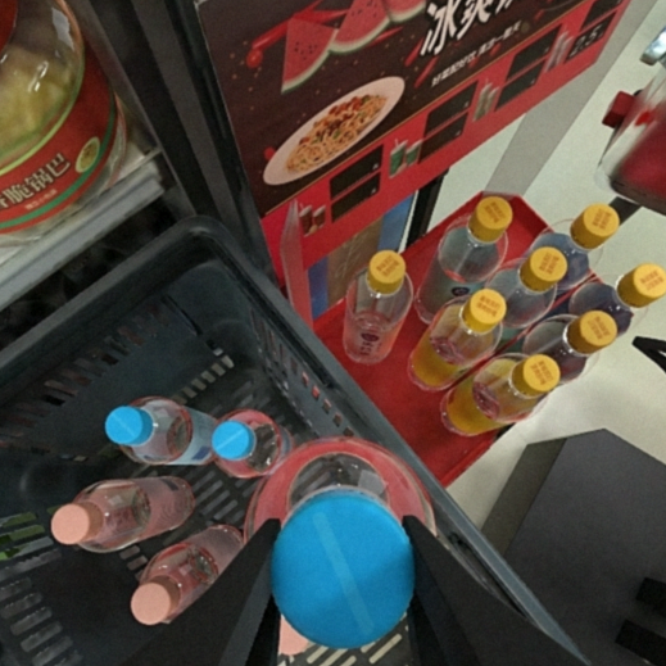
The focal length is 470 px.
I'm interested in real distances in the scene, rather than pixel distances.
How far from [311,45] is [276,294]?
16.2 cm

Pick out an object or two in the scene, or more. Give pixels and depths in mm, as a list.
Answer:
- shopping basket (194, 262): 381 mm
- red display stand (331, 130): 272 mm

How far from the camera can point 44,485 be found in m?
0.451

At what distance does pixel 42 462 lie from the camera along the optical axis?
44.1 cm

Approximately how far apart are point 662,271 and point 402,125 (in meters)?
0.241

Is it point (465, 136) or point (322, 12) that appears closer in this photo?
point (322, 12)

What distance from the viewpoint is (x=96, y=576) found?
420mm

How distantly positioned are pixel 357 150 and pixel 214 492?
409 millimetres

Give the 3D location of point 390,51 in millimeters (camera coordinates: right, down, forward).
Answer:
(29, -139, 256)

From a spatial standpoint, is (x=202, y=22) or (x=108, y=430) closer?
(x=202, y=22)

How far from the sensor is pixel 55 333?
13.65 inches

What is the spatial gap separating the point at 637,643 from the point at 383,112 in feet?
3.387

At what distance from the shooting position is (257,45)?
202 millimetres

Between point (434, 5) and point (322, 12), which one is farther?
point (434, 5)

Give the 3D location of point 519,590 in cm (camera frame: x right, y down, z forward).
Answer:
(12.0, 16.8, 28.7)

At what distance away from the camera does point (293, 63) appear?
22.1 centimetres

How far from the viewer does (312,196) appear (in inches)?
12.18

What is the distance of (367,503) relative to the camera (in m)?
0.090
